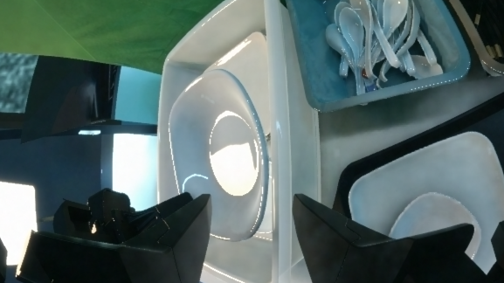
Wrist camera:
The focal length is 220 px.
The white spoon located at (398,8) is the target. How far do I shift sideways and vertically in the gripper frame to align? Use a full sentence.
The sideways and vertical offset from the gripper's axis to the white spoon located at (398,8) is 0.227 m right and 0.195 m up.
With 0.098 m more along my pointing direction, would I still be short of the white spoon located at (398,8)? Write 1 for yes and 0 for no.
1
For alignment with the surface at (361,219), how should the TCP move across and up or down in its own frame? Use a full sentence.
Aligning the claw with the surface at (361,219) in gripper coordinates takes 0.173 m right and 0.127 m down.
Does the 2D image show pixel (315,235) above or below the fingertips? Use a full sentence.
Pixel (315,235) appears below the fingertips in the 2D image.
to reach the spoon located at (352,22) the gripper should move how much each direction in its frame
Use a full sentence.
Measured from the fingertips in the gripper frame, the spoon located at (352,22) lies 0.174 m right, 0.171 m up and 0.243 m forward.
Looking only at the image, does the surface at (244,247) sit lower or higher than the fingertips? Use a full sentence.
The surface at (244,247) is lower in the image.
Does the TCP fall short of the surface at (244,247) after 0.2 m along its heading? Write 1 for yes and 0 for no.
1
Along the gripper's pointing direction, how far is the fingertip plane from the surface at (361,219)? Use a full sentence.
The forward distance from the fingertips along the gripper's axis to the surface at (361,219) is 0.151 m.
